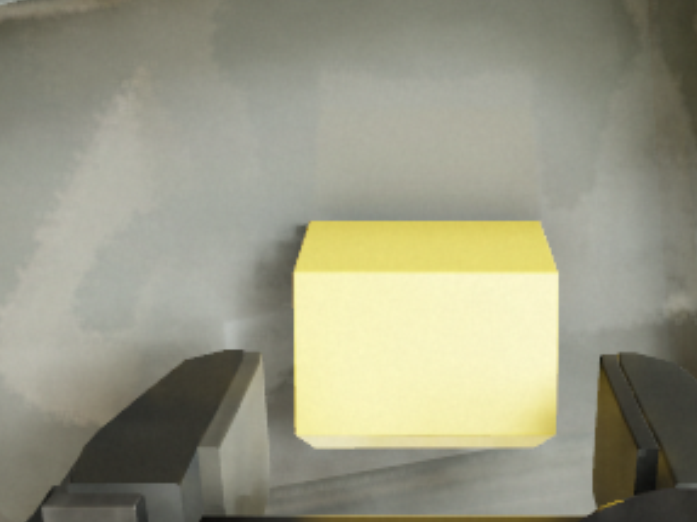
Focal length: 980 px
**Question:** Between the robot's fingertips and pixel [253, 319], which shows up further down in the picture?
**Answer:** The robot's fingertips.

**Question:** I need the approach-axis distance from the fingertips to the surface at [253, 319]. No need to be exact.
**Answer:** Approx. 4 cm.

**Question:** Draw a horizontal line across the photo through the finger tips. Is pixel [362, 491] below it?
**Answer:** Yes.

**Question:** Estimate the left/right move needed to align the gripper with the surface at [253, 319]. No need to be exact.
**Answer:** Left: 3 cm.

